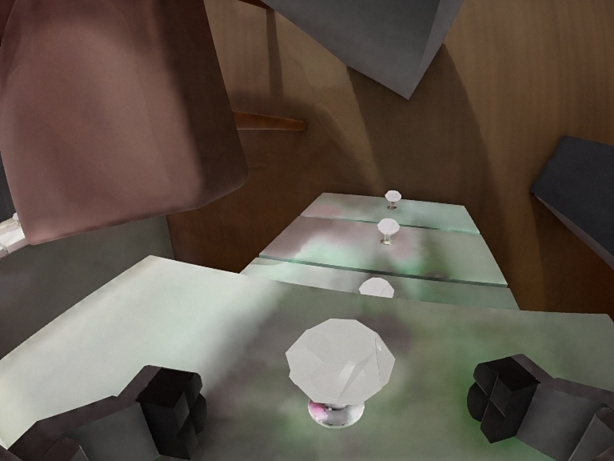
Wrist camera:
- Is the spot at <76, 226> within a radius of 70 cm around the gripper fingertips?
- yep
- Is the spot at <64, 51> within a radius of 20 cm around the gripper fingertips?
- nope
- Is the spot at <401, 307> within a radius of 3 cm around the gripper fingertips?
- nope
